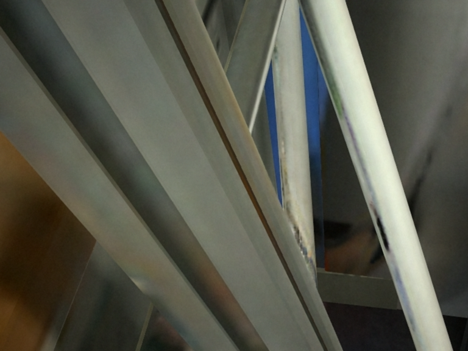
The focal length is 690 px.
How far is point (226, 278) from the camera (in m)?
0.194
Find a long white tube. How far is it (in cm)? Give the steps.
Location: (406, 245)
Opposite edges: (359, 180), (396, 168)
Apparent size = √((396 - 359)² + (180 - 168)²) = 39 px
Actual size ≈ 3.2 cm
Depth = focal length · actual size / apparent size = 690 · 3.2 / 39 = 56.6 cm
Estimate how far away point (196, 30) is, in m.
0.158
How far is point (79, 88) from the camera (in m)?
0.147
